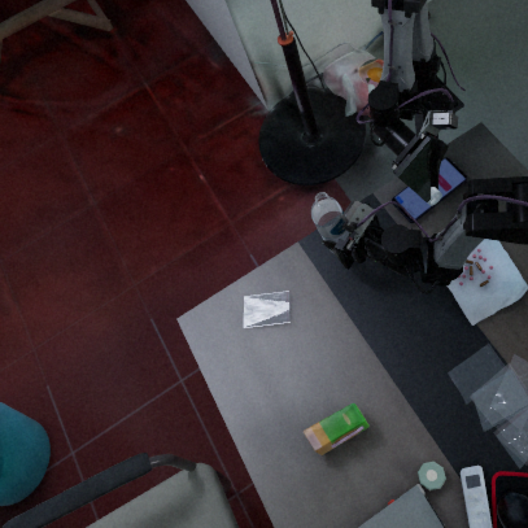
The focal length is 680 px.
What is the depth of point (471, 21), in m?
2.677
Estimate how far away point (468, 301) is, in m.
1.369
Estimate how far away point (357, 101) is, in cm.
248.8
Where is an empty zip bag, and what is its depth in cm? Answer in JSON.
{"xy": [511, 436], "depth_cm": 123.5}
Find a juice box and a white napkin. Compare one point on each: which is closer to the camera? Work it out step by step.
Juice box: pixel (332, 424), depth ≈ 123.9 cm
White napkin: pixel (488, 300), depth ≈ 136.4 cm
Compare the depths: 123.9 < 136.4
Closer to the camera: juice box
